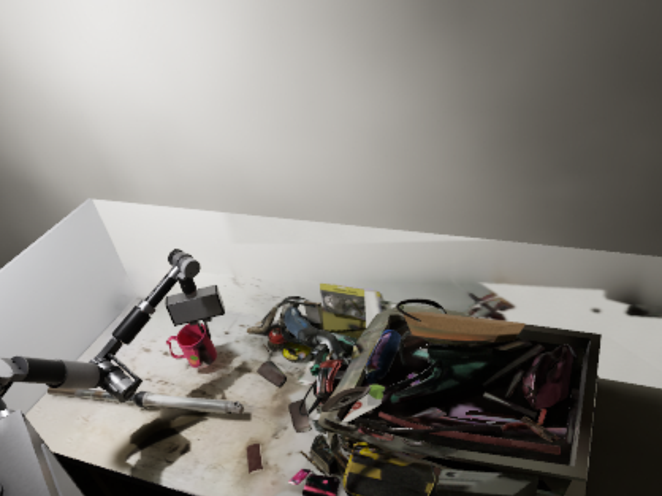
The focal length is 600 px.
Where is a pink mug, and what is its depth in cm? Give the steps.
Position in the image: (194, 347)
Endpoints: (181, 328), (201, 367)
Apparent span = √((201 − 181)² + (367 − 328)²) = 44 px
Physical span ≈ 13.6 cm
Distance = focal length × physical span ÷ apparent span = 600 × 13.6 ÷ 44 = 185.5 cm
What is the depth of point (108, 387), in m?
1.521
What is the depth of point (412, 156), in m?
1.436
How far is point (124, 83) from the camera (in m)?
1.612
